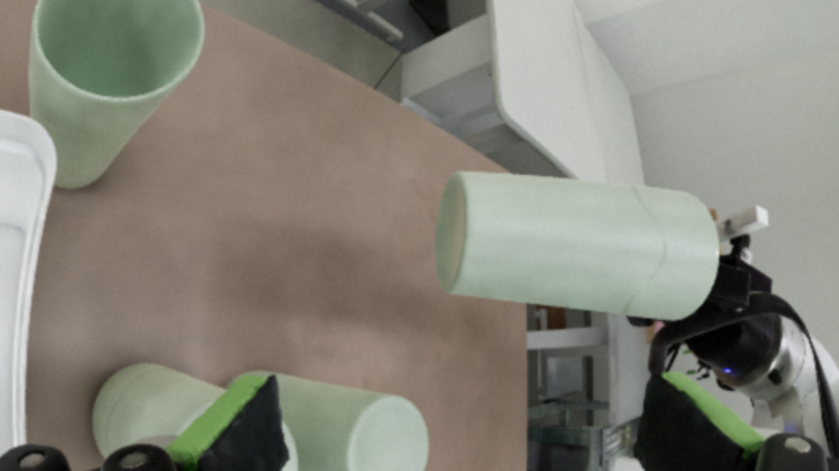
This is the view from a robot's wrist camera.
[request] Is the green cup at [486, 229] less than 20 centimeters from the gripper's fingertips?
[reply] yes
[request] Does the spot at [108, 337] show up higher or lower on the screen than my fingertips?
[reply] higher
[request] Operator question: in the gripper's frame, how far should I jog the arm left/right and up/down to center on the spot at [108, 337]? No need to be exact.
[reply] 24 centimeters left; 3 centimeters down
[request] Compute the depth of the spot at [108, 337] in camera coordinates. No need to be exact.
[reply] about 26 centimeters
